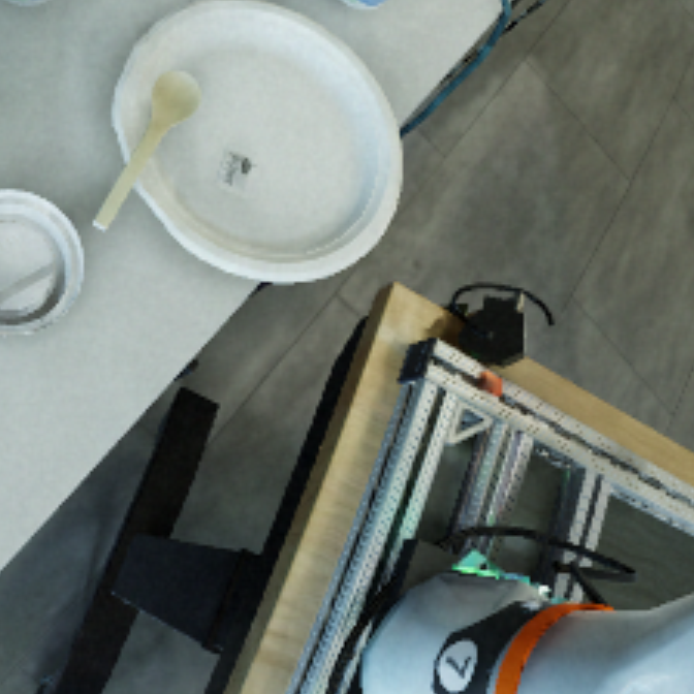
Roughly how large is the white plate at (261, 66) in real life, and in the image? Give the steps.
Real span ≈ 22.2 cm
Edge pixels: (150, 31), (368, 249)
Span in pixels = √((368 - 150)² + (249 - 31)²) = 308 px
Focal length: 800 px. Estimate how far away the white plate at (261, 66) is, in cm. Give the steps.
Distance = focal length · real span / span in pixels = 800 · 22.2 / 308 = 57.7 cm
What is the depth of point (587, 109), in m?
2.083
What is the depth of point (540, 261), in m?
1.837
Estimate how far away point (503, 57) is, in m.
2.002
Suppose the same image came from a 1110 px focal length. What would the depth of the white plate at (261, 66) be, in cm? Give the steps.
Distance = focal length · real span / span in pixels = 1110 · 22.2 / 308 = 80.0 cm
